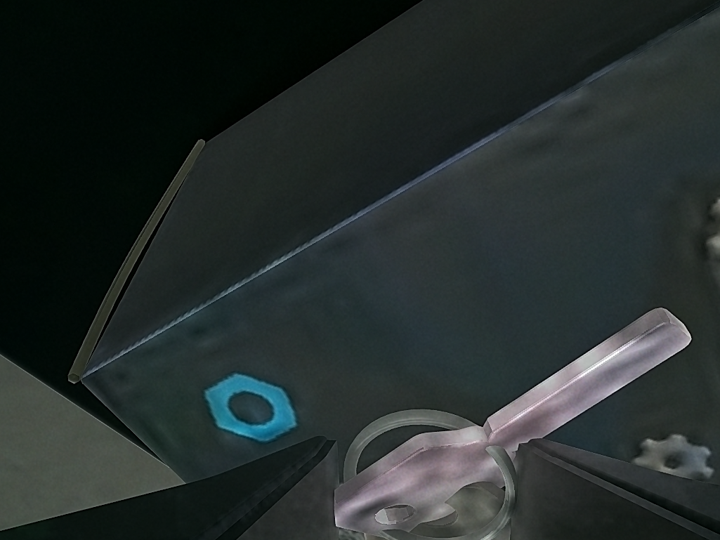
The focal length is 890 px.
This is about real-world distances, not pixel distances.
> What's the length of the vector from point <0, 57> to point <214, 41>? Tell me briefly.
It comes to 1.9 in.
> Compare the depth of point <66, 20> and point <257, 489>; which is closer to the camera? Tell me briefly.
Should be point <257, 489>.
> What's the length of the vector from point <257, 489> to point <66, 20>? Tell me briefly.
Roughly 6.3 in in a straight line.
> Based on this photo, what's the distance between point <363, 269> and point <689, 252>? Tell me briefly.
approx 1.6 in
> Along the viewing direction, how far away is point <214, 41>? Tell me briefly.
About 7.5 in.
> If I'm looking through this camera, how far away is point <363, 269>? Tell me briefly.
I'd estimate 4.6 in.
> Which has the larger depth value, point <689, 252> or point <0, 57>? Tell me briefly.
I'd go with point <0, 57>.
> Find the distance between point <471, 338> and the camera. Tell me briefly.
I'd say 4.8 in.
